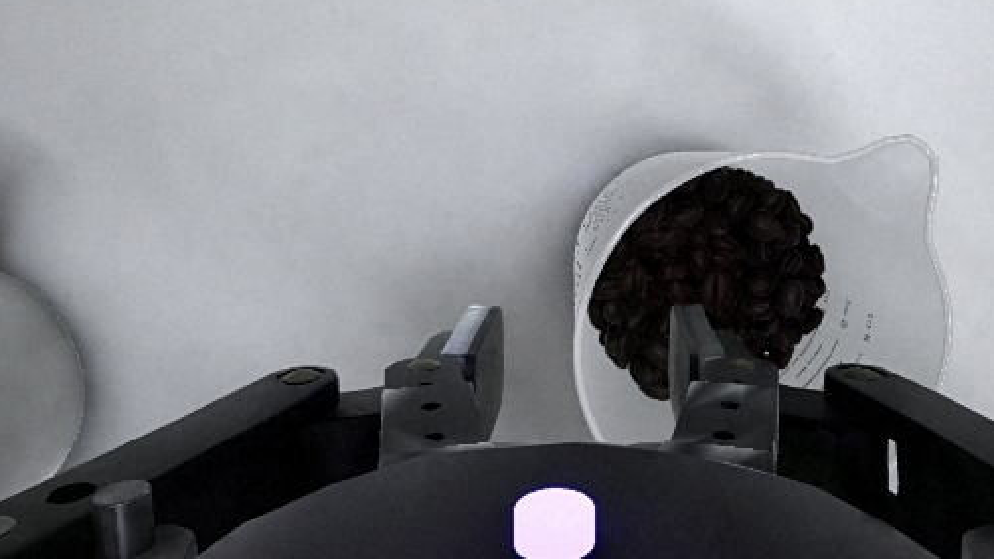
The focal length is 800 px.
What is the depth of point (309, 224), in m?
0.240
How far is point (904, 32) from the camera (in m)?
0.256
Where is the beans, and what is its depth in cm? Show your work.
Pixel: (785, 202)
Edge pixels: (735, 257), (774, 186)
Apparent size = sqrt((774 - 735)^2 + (257 - 186)^2) = 81 px
True size ≈ 2.2 cm
Depth = focal length * true size / apparent size = 800 * 2.2 / 81 = 21.7 cm
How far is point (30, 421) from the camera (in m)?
0.208
